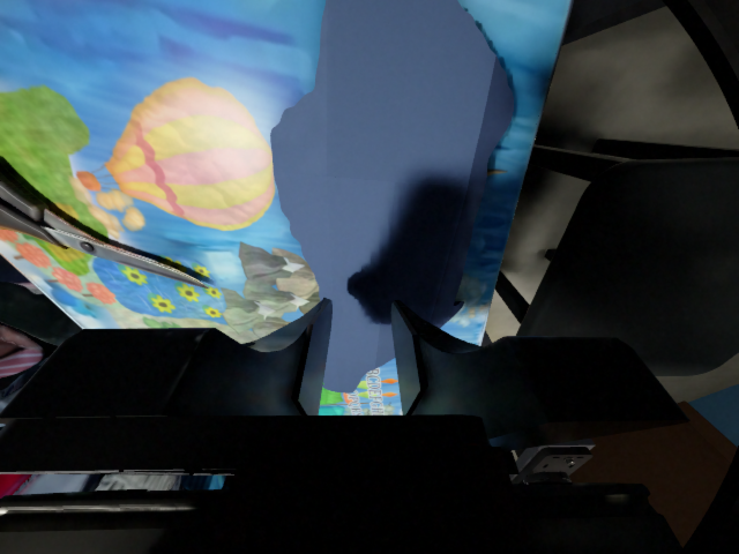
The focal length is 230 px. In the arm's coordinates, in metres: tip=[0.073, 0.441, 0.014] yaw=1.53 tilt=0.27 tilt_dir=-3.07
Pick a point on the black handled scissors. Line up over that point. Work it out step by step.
Black handled scissors: pixel (28, 217)
Where the gripper would land: (362, 277)
Gap right in the image ~ -0.232 m
Gap up in the image ~ 0.026 m
Image right, in the arm's axes = (cos(yaw), sin(yaw)) = (cos(1.53), sin(1.53)) = (0.041, 0.999)
Image up, in the arm's axes = (-sin(yaw), cos(yaw)) = (-0.999, 0.041)
Move = gap right * image right + gap up * image up = -0.232 * (0.041, 0.999) + 0.026 * (-0.999, 0.041) = (-0.035, -0.231) m
Goal = tip + move = (0.073, 0.441) + (-0.035, -0.231) = (0.038, 0.210) m
Length of the move = sqrt((-0.035)**2 + (-0.231)**2) = 0.234 m
Lined up already (within 0.02 m)? 0.234 >= 0.02, so no
